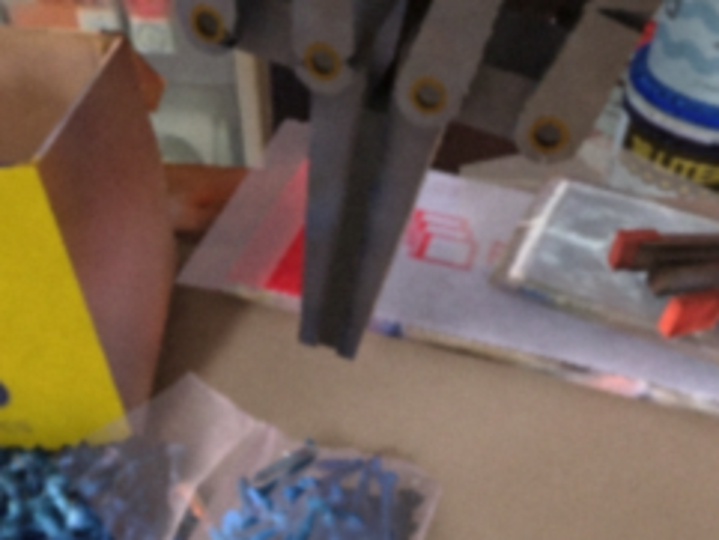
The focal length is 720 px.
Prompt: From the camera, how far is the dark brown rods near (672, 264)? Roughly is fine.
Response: 27 centimetres

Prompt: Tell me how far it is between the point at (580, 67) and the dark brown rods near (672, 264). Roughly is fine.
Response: 19 centimetres

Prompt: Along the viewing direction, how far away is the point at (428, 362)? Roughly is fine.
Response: 27 centimetres

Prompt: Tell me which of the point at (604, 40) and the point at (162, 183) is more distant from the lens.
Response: the point at (162, 183)

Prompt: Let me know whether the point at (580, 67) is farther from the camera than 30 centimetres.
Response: no

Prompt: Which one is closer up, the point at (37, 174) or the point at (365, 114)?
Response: the point at (365, 114)

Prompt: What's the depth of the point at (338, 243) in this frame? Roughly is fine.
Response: 15 centimetres

